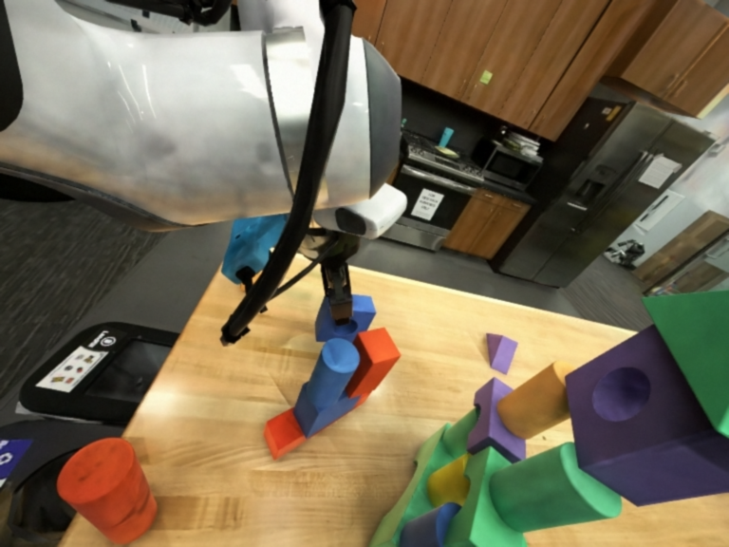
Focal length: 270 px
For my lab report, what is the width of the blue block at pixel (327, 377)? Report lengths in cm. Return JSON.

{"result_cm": 3.6}

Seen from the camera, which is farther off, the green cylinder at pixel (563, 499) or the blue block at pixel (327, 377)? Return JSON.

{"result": "blue block"}

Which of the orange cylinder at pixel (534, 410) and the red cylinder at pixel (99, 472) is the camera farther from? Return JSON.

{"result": "orange cylinder"}

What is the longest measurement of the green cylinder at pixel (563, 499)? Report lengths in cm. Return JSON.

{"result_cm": 7.5}

